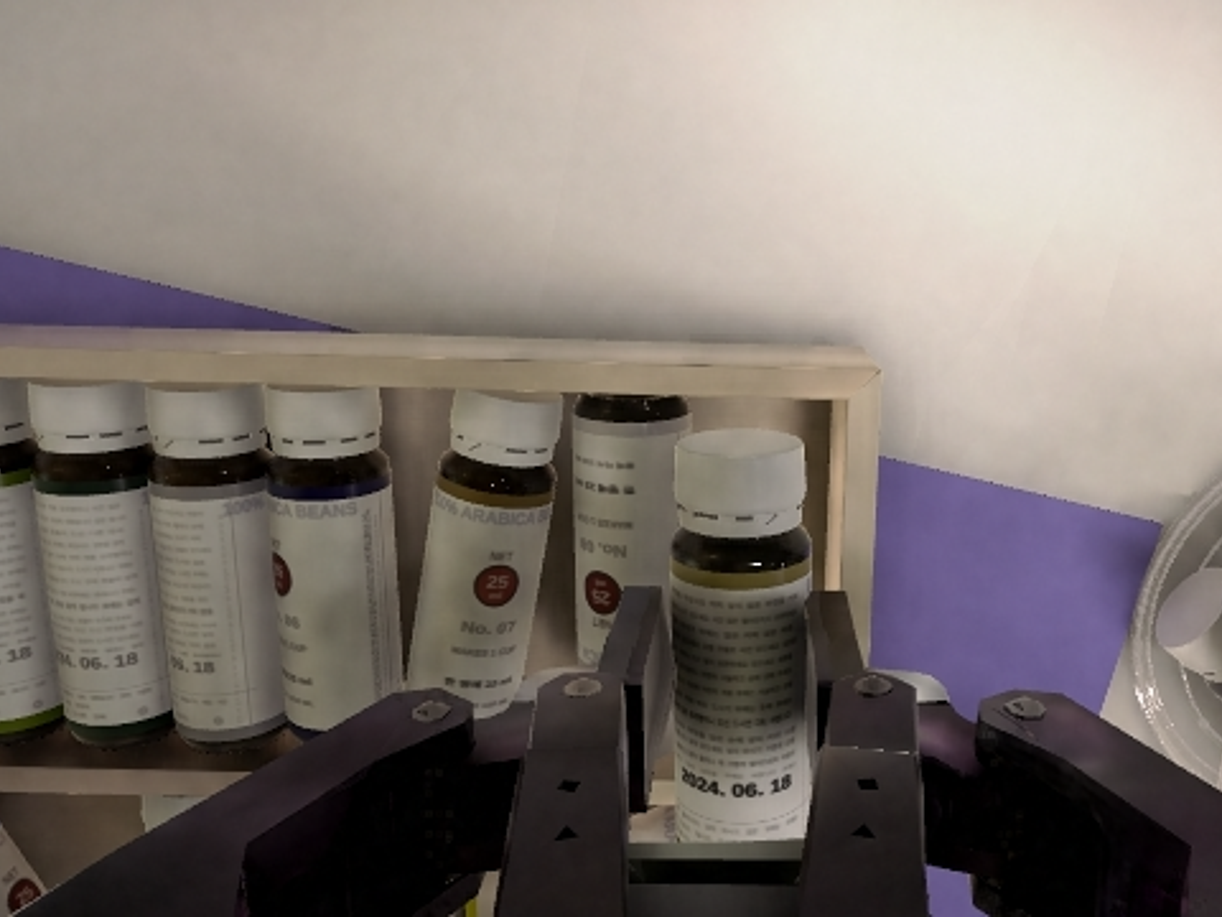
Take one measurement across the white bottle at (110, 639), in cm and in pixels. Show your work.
True size ~ 6.3 cm
Opposite edges: (93, 453), (120, 748)
Apparent size = sqrt((120 - 93)**2 + (748 - 453)**2) = 296 px
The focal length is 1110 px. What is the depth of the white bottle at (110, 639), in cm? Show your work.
Depth = focal length * true size / apparent size = 1110 * 6.3 / 296 = 23.6 cm
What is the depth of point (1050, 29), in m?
0.222
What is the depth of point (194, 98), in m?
0.225
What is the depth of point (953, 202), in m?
0.230
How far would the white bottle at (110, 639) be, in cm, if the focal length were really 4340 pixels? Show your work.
Depth = focal length * true size / apparent size = 4340 * 6.3 / 296 = 92.4 cm
